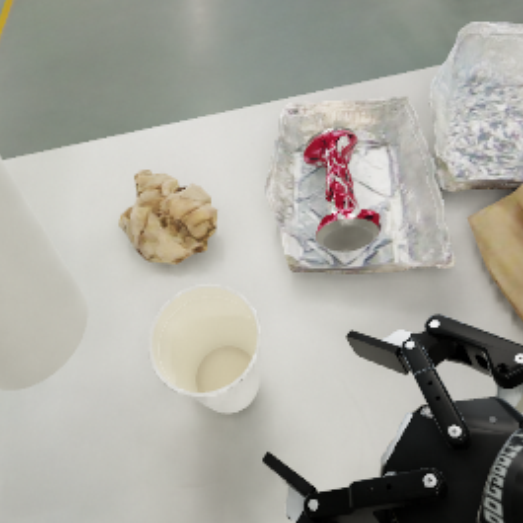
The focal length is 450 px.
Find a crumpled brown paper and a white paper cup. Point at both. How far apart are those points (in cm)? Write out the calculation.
Crumpled brown paper: pixel (162, 224), depth ≈ 44.5 cm
White paper cup: pixel (192, 336), depth ≈ 36.7 cm
Gap in the image plane ≈ 9.5 cm
Depth gap = 44.5 - 36.7 = 7.8 cm
Total distance = √(gap in the image plane² + depth gap²) = √(9.5² + 7.8²) = 12.3 cm
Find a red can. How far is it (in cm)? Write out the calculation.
Position in the image: (324, 145)
Opposite edges: (334, 128), (352, 250)
Apparent span = √((352 - 334)² + (250 - 128)²) = 123 px
Real span ≈ 12.3 cm
Depth = focal length · real span / apparent span = 450 · 12.3 / 123 = 45.0 cm
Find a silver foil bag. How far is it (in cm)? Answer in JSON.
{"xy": [490, 87], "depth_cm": 53.0}
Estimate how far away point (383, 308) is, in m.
0.398
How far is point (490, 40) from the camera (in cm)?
49.3
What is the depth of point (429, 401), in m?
0.224
